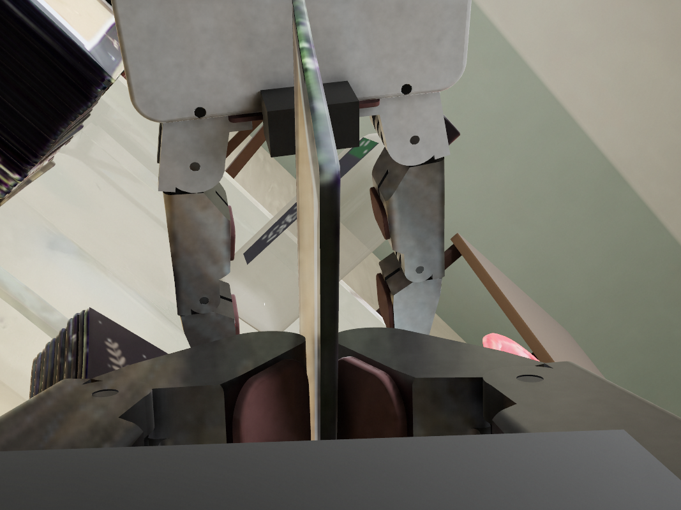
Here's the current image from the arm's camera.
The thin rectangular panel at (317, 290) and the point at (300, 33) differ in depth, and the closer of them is the thin rectangular panel at (317, 290).
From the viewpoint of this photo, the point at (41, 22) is 43.0 cm away.
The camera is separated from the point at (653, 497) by 3.8 cm.
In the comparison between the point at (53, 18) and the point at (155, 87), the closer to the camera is the point at (155, 87).
